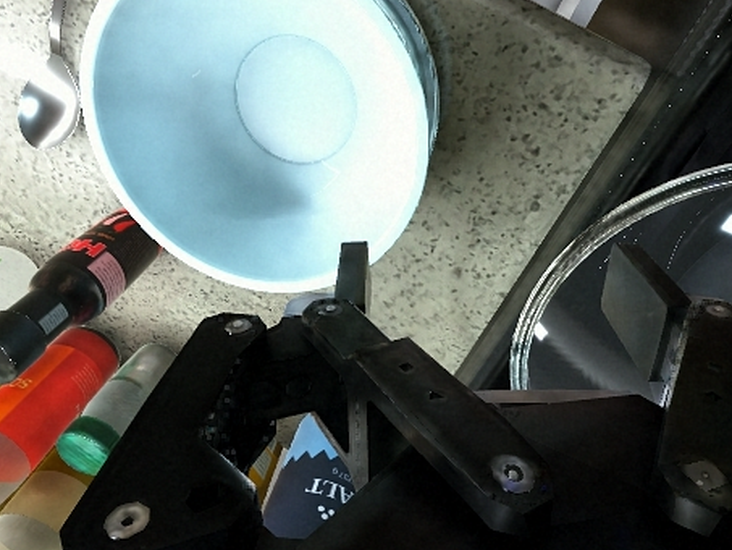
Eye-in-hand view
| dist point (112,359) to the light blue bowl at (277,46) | 0.305 meters |
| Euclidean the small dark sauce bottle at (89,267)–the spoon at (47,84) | 0.134 meters |
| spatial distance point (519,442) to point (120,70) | 0.319 meters |
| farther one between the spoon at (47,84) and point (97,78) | the spoon at (47,84) |
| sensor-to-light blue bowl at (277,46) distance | 0.364 meters |
